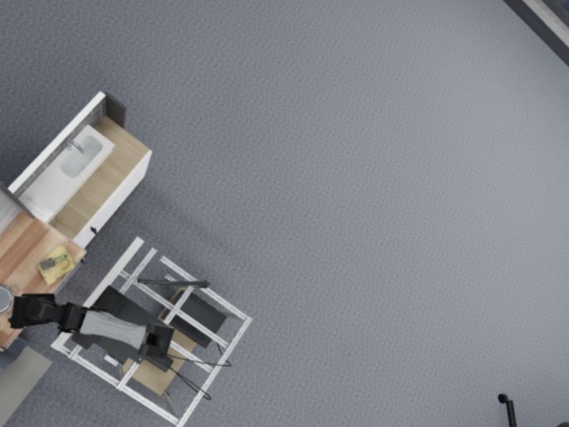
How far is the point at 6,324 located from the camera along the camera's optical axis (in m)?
1.550

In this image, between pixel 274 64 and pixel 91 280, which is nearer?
pixel 91 280

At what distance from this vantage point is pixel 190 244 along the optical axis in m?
2.393

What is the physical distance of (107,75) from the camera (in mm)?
2376

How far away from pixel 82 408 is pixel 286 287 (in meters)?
1.116

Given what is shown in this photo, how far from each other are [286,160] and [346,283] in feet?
2.535

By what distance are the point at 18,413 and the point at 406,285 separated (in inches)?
81.05

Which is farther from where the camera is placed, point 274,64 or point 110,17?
point 274,64

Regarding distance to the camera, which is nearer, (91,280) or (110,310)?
(110,310)

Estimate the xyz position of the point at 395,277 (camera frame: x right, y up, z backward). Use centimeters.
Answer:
(65.3, -37.8, -277.8)

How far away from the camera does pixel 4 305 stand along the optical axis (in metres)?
1.531

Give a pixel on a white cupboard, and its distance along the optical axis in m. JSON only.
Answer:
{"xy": [103, 211], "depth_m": 1.884}

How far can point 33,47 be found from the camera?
7.462ft

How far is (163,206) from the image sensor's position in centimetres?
237.5

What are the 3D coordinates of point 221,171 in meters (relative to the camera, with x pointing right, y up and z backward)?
(-0.336, 0.222, -2.506)

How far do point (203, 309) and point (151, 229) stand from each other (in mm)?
555

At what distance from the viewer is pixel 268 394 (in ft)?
7.927

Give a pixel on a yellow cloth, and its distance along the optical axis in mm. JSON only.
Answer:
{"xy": [54, 273], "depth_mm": 1615}

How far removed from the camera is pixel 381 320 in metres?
2.705
